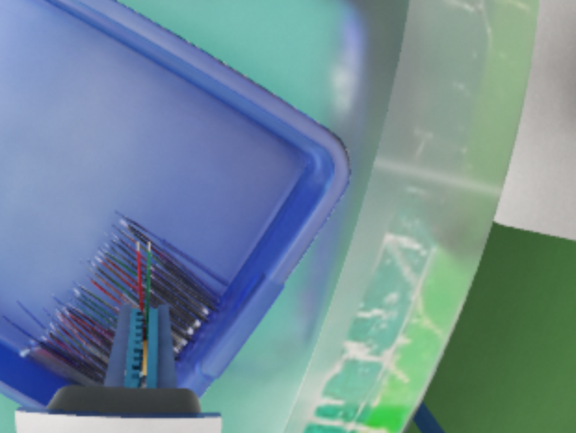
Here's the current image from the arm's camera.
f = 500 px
Depth of the thin black sleeved wires seen at x=177, y=275 from the viewer?
=> 8.0 inches, roughly.
distance camera point x=549, y=95
=> It's about 24.1 inches away.
camera to point x=86, y=13 distance pls
=> Roughly 6.3 inches from the viewpoint.
Now find how far point x=13, y=112 is from the thin black sleeved wires seen at x=177, y=275.
=> approx 3.8 inches
Checking: how far is point x=130, y=51 from my camera right now?
=> It's 7.0 inches away.
What's the distance to point x=32, y=77 from the camera position?
=> Around 6.8 inches.
What's the camera depth reading for point x=13, y=112?
=> 6.9 inches, roughly.
